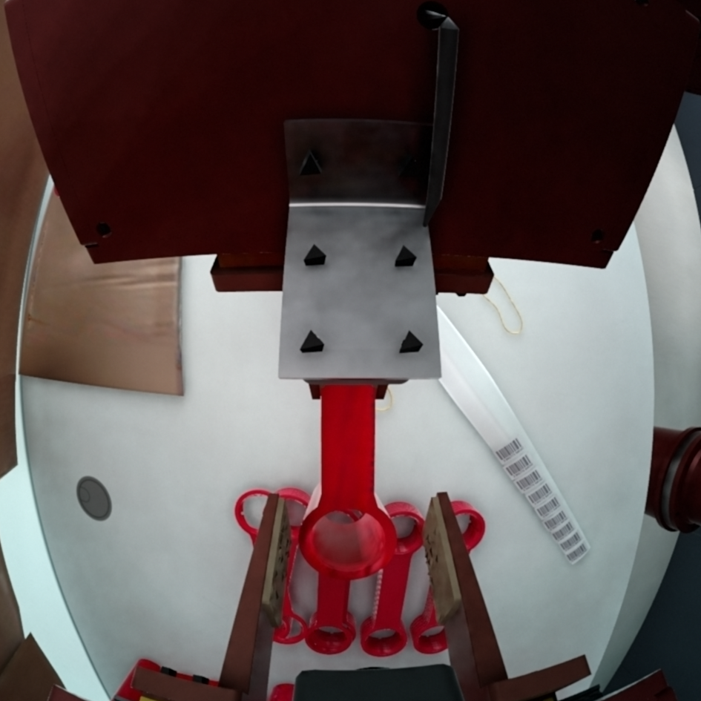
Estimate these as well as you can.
1. Find the distance between the white barcode label strip at (458, 367) and the camera. A rough figure will do. Write numbers in words.
twenty-six centimetres
2. Pixel (307, 374) vs the flat red bar at (335, 589), which is nearer the lens?
pixel (307, 374)
3. Checking: how far is pixel (469, 647) from my camera right now? A rough figure will do. Write numbers in words.
six centimetres
4. Can you measure pixel (507, 95) to the flat red bar at (335, 589)? A rough figure will do. Write numbers in words.
thirty centimetres
5. how far apart pixel (480, 603) and the white barcode label strip at (458, 367)
A rough figure will do. Write numbers in words.
twenty centimetres
6. Let me know the depth of pixel (5, 371). A rough figure will do. Write numbers in words.
twenty-four centimetres
7. Find the distance between pixel (242, 280) and the camera. A rough figure will do. Write numbers in words.
nine centimetres
8. need distance pixel (469, 647) to pixel (307, 374)
A rough figure will do. Write numbers in words.
eight centimetres
